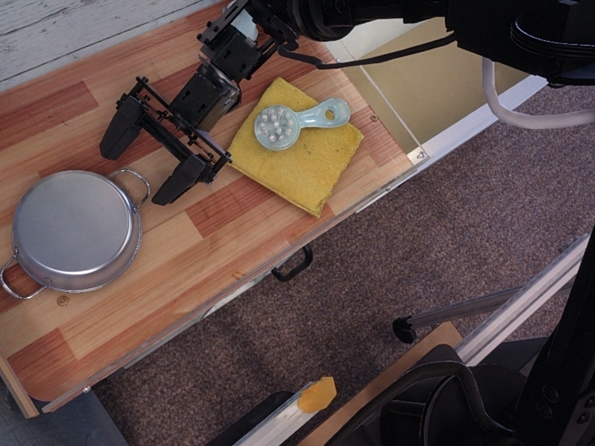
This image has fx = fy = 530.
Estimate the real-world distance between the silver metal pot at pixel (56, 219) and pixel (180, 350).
0.57 m
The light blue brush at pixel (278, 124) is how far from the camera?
0.46 m
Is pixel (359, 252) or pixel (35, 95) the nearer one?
pixel (35, 95)
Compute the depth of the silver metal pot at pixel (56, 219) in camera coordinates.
0.39 m
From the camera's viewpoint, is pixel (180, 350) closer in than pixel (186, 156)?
nope
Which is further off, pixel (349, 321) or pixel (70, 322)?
pixel (349, 321)
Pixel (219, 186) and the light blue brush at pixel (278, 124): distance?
0.07 m
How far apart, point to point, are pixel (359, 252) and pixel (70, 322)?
0.73 m
